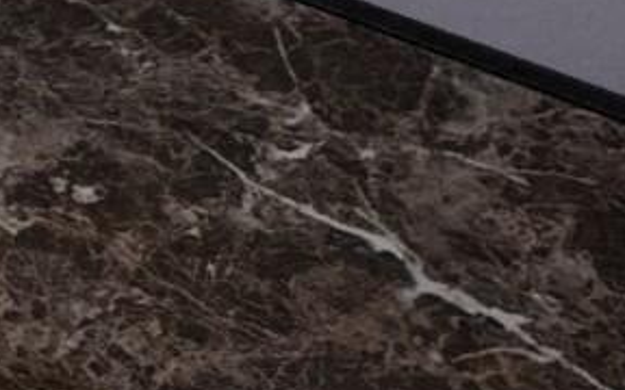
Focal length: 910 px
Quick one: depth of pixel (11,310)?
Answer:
Approximately 0.415 meters.
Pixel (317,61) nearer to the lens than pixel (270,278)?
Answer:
Nope
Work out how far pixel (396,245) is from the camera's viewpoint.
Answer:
Somewhere near 0.452 meters.
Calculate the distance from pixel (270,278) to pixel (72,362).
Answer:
They're about 0.097 meters apart.
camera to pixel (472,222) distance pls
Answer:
0.463 meters from the camera.
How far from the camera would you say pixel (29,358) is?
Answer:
I'd estimate 0.404 meters.
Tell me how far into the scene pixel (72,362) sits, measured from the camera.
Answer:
It's roughly 0.404 meters from the lens.
